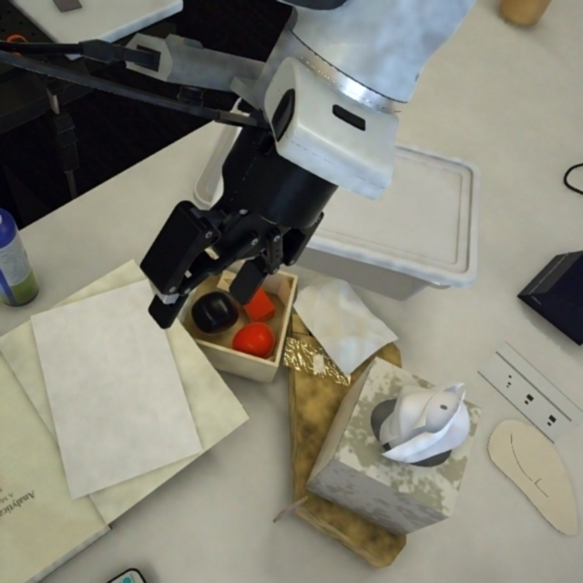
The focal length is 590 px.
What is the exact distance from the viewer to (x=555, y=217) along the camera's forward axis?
0.96 meters

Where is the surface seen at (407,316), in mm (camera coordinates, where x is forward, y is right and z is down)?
(819, 162, 35)

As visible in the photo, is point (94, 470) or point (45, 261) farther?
point (45, 261)

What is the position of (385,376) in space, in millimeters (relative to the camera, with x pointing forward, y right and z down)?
(561, 90, 81)

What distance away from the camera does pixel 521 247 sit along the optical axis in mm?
919

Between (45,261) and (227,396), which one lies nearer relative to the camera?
(227,396)

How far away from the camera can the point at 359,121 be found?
32.2 cm

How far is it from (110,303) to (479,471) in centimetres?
49.1

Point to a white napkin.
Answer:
(346,339)

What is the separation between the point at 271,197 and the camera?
0.37m

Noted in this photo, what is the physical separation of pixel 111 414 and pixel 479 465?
447mm

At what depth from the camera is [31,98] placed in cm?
70.7

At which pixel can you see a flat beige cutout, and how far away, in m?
(547, 485), 0.731 m

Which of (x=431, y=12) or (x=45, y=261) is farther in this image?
(x=45, y=261)

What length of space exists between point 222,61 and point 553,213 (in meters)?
0.75

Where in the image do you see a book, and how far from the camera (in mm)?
(27, 555), 559 mm

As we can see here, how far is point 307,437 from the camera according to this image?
653 millimetres

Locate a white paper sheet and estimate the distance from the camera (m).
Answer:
(125, 406), 0.632 m

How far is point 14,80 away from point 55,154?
110 millimetres

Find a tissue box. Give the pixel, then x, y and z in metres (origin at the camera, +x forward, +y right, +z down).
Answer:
[394, 472], at (0.517, 0.091, 0.159)

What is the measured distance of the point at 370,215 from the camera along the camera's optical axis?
74.4 centimetres

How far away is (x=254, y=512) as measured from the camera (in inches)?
25.86
